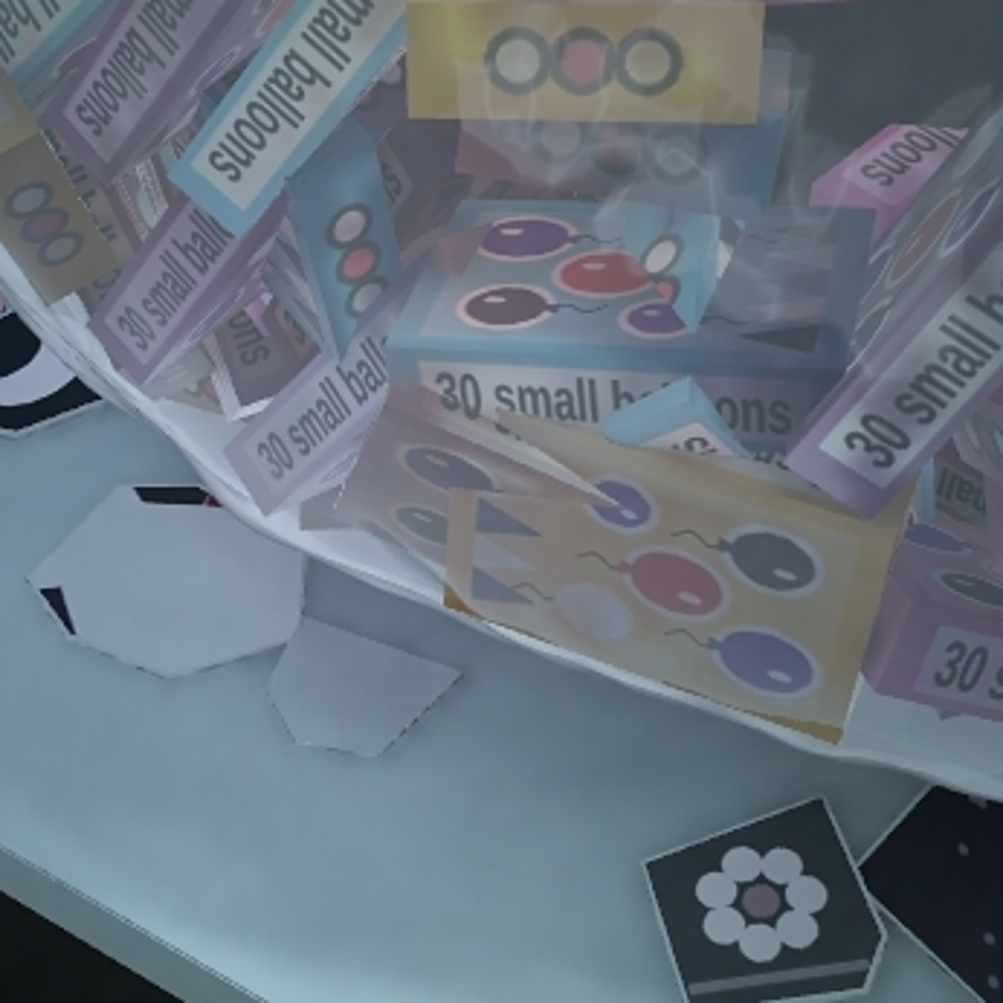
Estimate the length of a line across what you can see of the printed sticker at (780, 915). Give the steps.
Physical span ≈ 5.0 cm
Endpoints: (668, 953), (866, 887)
Apparent span = √((866 − 668)² + (953 − 887)²) = 209 px
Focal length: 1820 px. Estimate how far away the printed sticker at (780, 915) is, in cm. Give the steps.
Depth = focal length × physical span / apparent span = 1820 × 5.0 / 209 = 43.5 cm
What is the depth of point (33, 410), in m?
0.618
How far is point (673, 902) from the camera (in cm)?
44.2
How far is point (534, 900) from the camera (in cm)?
45.2
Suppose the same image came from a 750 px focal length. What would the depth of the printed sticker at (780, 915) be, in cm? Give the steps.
Depth = focal length × physical span / apparent span = 750 × 5.0 / 209 = 17.9 cm
